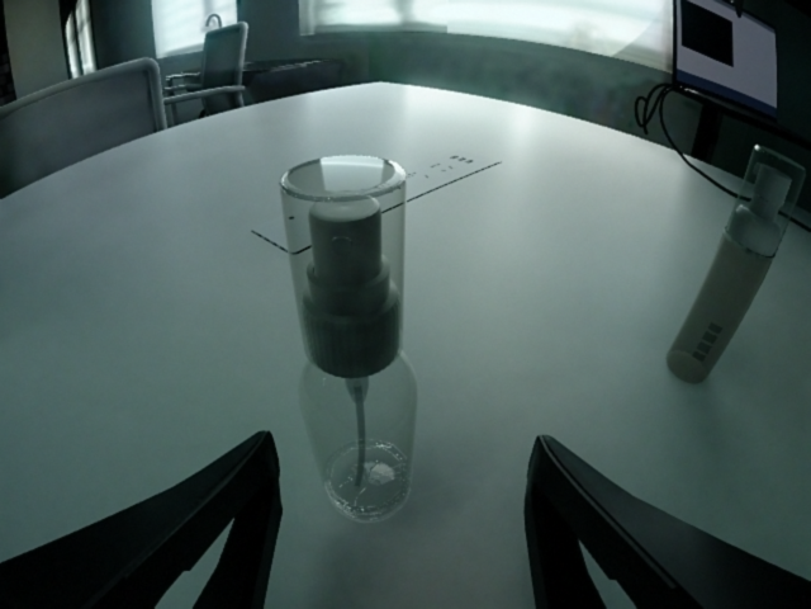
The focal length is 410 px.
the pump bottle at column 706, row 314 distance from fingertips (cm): 16.7
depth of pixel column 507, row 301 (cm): 23.8
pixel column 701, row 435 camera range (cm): 15.6
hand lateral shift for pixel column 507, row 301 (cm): right by 6.2
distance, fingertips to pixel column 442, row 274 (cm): 17.5
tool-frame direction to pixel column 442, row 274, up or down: down
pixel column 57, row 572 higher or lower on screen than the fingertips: lower
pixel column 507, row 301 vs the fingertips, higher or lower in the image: higher
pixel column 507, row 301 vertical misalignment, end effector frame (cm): down by 2.2
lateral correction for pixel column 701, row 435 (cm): right by 14.7
